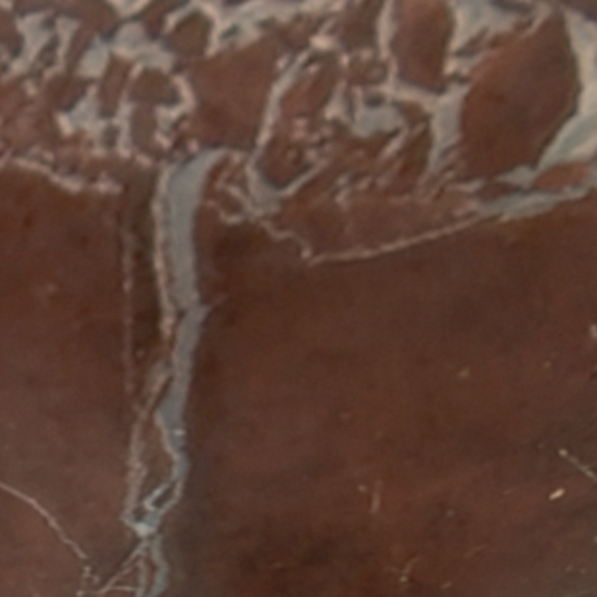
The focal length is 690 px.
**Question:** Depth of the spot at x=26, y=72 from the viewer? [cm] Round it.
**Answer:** 7 centimeters or so.

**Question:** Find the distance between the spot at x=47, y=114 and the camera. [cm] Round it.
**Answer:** Around 7 centimeters.

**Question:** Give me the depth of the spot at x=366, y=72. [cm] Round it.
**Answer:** Looks like 8 centimeters.

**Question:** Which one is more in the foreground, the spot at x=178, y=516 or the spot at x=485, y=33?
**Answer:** The spot at x=485, y=33 is nearer the lens.

